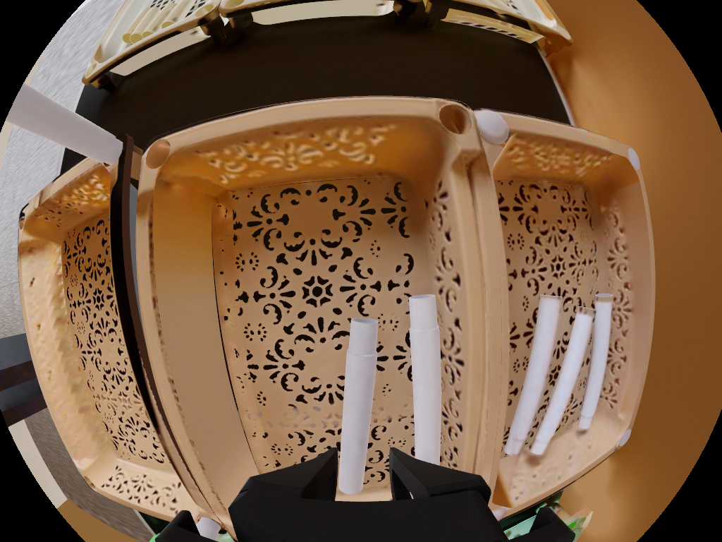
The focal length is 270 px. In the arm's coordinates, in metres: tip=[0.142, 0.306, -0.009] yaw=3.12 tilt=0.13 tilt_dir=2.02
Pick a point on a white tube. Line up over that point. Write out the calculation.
White tube: pixel (555, 400)
Where the gripper would land: (360, 432)
Offset right in the picture ≈ 0.167 m
Offset up in the picture ≈ -0.006 m (measured parallel to the ground, though from here the point appears above the landing spot)
Picture right, in the arm's axes = (cos(yaw), sin(yaw)) = (cos(3.12), sin(3.12)) = (-1.000, 0.022)
Picture up, in the arm's axes = (-sin(yaw), cos(yaw)) = (-0.022, -1.000)
Move = offset right · picture right + offset up · picture up = 0.167 · (-1.000, 0.022) + (-0.006) · (-0.022, -1.000) = (-0.167, 0.010) m
Target = tip + move = (0.142, 0.306) + (-0.167, 0.010) = (-0.025, 0.316) m
Distance to move = √((-0.167)² + 0.010²) = 0.167 m
Lined up before moving (within 0.02 m)? 0.167 ≥ 0.02, so no
